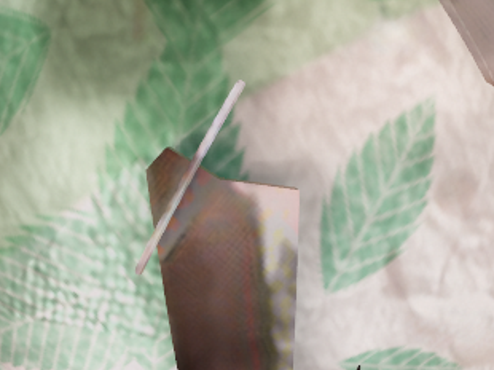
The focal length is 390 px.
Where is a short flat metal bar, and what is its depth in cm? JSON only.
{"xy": [222, 273], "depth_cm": 9.7}
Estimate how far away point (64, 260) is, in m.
0.101
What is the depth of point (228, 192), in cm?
9.2
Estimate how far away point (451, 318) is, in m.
0.109
